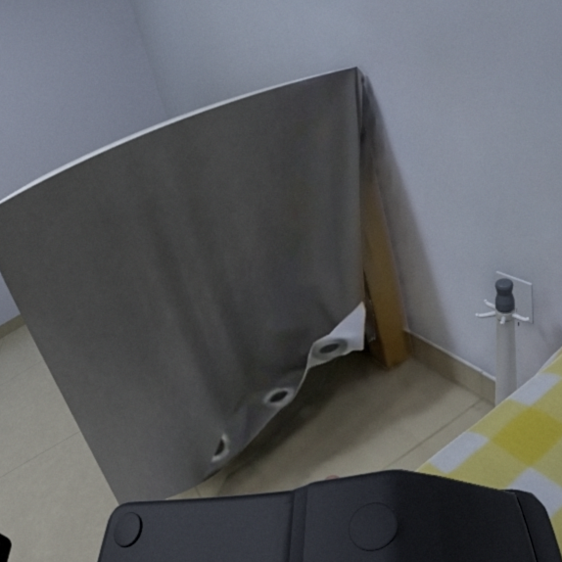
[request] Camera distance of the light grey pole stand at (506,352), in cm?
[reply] 74.0 centimetres.
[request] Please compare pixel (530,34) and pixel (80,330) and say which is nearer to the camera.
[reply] Pixel (530,34) is nearer.
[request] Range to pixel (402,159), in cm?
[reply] Its depth is about 96.1 centimetres.
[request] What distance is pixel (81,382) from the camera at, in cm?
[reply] Roughly 86.0 centimetres from the viewpoint.
